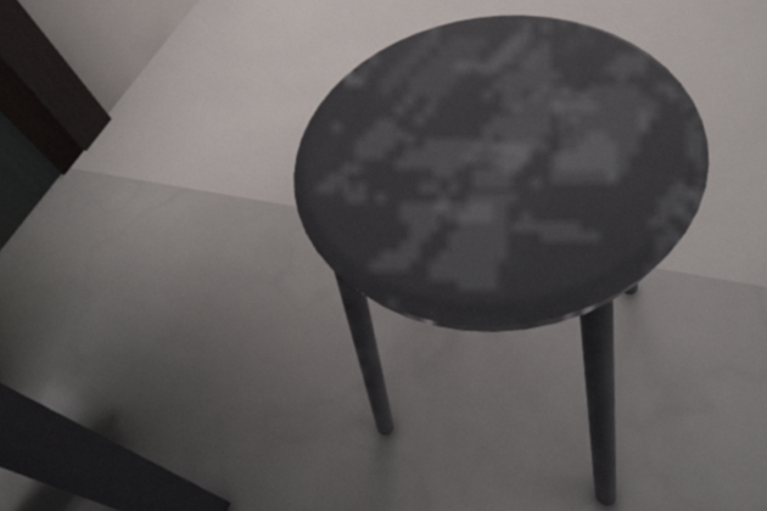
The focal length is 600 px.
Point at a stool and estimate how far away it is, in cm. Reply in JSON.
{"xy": [576, 159], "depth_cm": 44.9}
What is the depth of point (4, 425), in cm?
46.7
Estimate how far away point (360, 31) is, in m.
1.385
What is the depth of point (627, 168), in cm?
43.4
